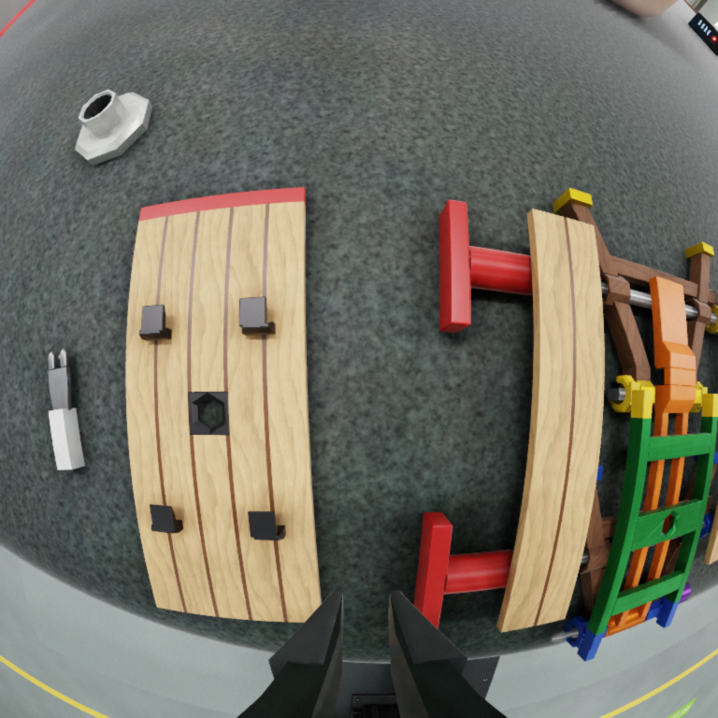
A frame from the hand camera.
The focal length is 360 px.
[request] I need to know: is pixel (598,601) nearer the camera than pixel (599,195) is? Yes or no?
[reply] yes
[request] How far does the camera sit from the orange toy fork @ (678,377)? Tell me briefly.
[reply] The orange toy fork @ (678,377) sits 11.7 centimeters from the camera.
[request] i need the depth for the table @ (250,328)
Use a full sentence.
[reply] The distance between the lens and the table @ (250,328) is 11.8 centimeters.
[request] Please tell me the depth of the white pronged block @ (67,437) as seen from the camera. Use a full sentence.
[reply] From where the picture was taken, the white pronged block @ (67,437) is about 11.5 centimeters away.
[request] Which one is closer up, pixel (112,54) or the red t-shaped bar @ (454,256)? Use a full sentence.
[reply] In the comparison between pixel (112,54) and the red t-shaped bar @ (454,256), the closer to the camera is the red t-shaped bar @ (454,256).
[request] How far does the camera sit from the bench @ (568,322)? Use a full sentence.
[reply] In this image, the depth of the bench @ (568,322) is roughly 11.5 centimeters.
[request] In three-dimensional space, how far apart are the orange toy fork @ (678,377) and the red t-shaped bar @ (454,256)? Use a full sentence.
[reply] The distance of the orange toy fork @ (678,377) from the red t-shaped bar @ (454,256) is about 11.8 centimeters.
